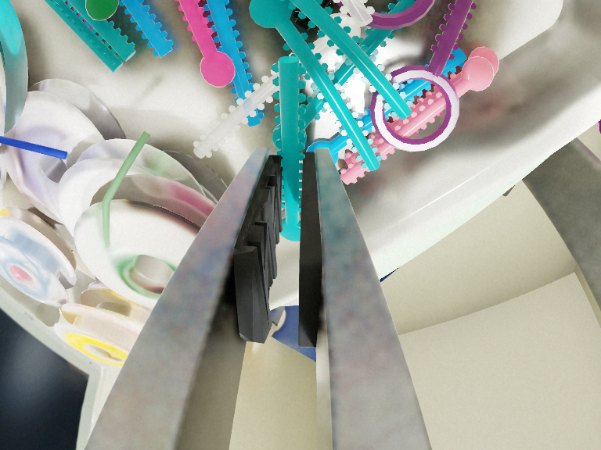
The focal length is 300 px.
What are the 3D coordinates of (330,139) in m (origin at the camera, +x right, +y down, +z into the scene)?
(0.010, -0.028, 0.095)

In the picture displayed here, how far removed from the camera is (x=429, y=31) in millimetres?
68

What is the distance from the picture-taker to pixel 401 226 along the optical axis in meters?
0.09

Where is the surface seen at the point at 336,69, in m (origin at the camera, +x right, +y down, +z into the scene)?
(0.010, -0.044, 0.078)

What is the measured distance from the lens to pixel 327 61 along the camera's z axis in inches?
3.01

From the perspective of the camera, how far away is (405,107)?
7.4cm

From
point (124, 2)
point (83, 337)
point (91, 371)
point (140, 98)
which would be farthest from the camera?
point (91, 371)

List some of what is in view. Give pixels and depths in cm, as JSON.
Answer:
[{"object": "teal ligature stick", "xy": [291, 148], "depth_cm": 7.0}, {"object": "purple ring ligature stick", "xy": [384, 22], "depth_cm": 5.9}, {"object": "plum ring ligature stick", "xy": [428, 142], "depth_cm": 8.3}, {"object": "elastic chain spool", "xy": [44, 273], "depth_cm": 9.4}]

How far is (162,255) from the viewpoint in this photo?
8.0cm

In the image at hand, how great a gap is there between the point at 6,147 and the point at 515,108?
18.1cm

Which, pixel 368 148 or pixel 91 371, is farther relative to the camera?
pixel 91 371

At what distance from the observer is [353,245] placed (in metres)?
0.04

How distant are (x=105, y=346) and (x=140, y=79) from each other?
0.12 m

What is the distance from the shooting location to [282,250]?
4.66 inches

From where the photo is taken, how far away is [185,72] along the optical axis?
7.8cm

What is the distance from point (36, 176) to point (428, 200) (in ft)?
0.47

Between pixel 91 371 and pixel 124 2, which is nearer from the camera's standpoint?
pixel 124 2

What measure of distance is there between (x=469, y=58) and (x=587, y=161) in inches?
20.26
